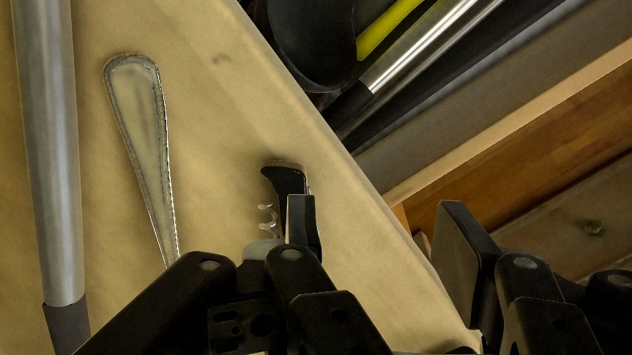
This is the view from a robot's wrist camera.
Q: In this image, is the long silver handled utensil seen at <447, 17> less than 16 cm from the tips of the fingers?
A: No
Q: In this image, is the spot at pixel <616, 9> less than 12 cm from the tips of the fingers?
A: No
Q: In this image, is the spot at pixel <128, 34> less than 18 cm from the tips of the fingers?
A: Yes
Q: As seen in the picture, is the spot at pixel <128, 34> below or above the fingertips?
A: Above
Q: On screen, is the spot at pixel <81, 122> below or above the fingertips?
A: Above
